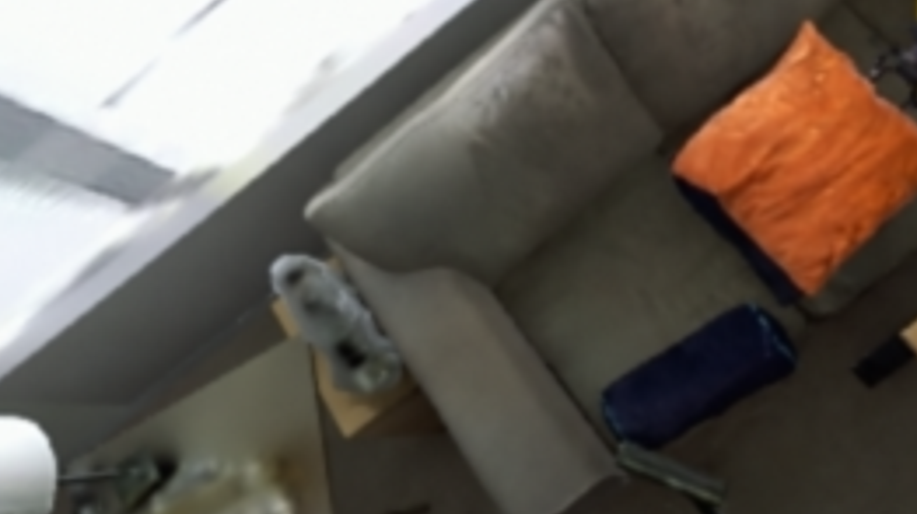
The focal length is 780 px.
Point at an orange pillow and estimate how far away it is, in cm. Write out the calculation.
Pixel: (827, 194)
Edge pixels: (740, 94), (877, 227)
Span in pixels = √((877 − 740)² + (227 − 94)²) = 191 px
True span ≈ 37.4 cm
Depth = focal length × true span ÷ span in pixels = 780 × 37.4 ÷ 191 = 152.7 cm
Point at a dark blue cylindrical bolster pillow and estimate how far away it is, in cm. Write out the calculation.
Pixel: (659, 407)
Edge pixels: (609, 427), (783, 328)
Span in pixels = √((783 − 609)² + (427 − 328)²) = 200 px
True span ≈ 42.4 cm
Depth = focal length × true span ÷ span in pixels = 780 × 42.4 ÷ 200 = 165.4 cm
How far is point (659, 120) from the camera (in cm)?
186.7
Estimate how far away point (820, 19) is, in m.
1.91
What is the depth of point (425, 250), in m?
1.70
